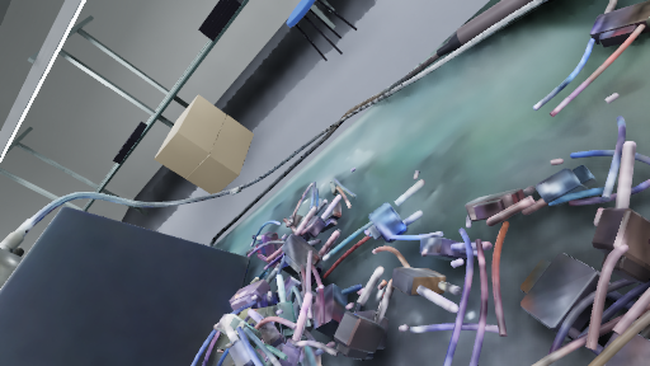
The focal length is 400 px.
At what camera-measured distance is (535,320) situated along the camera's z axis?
0.15m

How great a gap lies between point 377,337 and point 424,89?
0.19 m

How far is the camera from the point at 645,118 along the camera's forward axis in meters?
0.16

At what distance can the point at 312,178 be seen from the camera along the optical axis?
0.36 m

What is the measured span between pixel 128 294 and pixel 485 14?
0.986ft

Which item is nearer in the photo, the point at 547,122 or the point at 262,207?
the point at 547,122

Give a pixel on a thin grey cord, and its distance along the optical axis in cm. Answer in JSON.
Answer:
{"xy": [428, 71], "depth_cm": 28.5}

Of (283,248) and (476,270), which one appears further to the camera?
(283,248)

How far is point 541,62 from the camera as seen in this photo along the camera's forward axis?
0.715ft

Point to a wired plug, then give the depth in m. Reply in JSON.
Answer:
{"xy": [611, 29], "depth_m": 0.183}

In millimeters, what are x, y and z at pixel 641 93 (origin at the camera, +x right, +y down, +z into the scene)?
(130, -37, 163)

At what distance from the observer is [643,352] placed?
0.351ft

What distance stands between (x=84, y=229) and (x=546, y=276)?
0.911 feet

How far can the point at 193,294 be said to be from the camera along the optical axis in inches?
12.10

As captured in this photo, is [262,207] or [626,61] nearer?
[626,61]

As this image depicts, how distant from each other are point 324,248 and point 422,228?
5.9 cm

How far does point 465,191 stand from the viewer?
20.8 centimetres

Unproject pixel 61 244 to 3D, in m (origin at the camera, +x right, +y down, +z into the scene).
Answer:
(-0.172, 0.040, 0.260)

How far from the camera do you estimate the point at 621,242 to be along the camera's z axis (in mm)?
110
